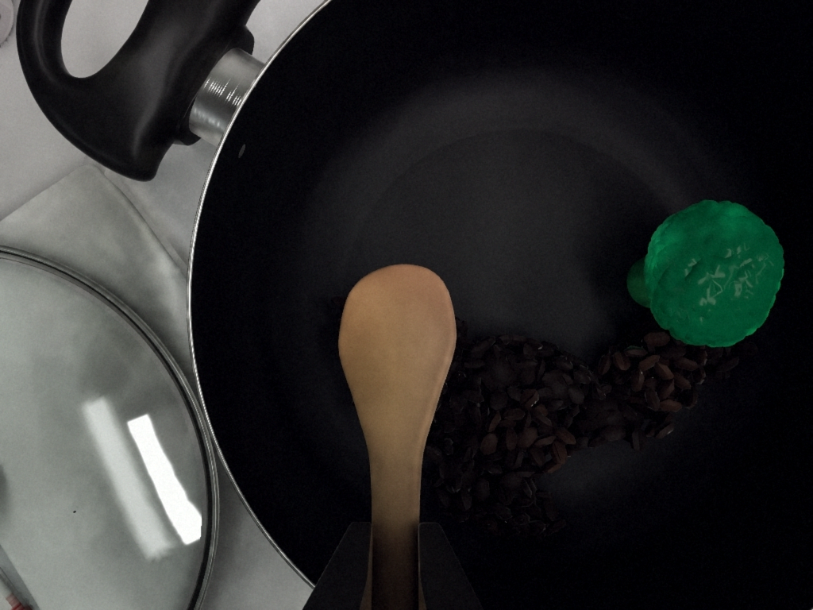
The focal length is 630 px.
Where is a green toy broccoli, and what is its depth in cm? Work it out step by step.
Location: (707, 264)
Edges: (669, 330), (755, 214)
Span in the image = √((755 - 669)² + (330 - 214)²) = 144 px
Real span ≈ 5.1 cm
Depth = focal length × real span / span in the image = 630 × 5.1 / 144 = 22.3 cm
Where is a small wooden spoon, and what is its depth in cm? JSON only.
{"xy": [402, 389], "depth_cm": 13.7}
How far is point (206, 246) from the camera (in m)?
0.203
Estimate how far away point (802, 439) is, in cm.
24.9
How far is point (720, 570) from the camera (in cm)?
23.2
